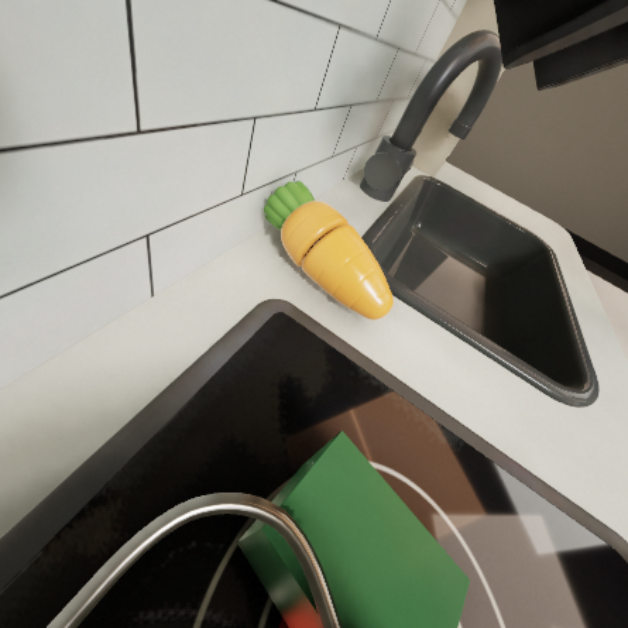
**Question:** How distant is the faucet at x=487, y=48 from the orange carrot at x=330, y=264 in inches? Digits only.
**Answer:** 8.6

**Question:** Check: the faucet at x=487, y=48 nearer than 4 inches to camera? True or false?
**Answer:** False

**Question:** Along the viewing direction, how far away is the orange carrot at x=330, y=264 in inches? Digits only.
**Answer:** 5.4

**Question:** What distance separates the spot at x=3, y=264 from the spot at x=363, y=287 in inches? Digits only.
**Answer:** 4.7

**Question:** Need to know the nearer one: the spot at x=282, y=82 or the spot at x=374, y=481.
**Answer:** spot at x=374, y=481

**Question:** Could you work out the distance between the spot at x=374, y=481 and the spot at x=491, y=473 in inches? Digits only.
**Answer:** 3.2

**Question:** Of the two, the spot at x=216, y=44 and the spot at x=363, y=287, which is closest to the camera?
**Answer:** spot at x=216, y=44

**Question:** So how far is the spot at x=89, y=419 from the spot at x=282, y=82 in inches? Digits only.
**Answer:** 5.4

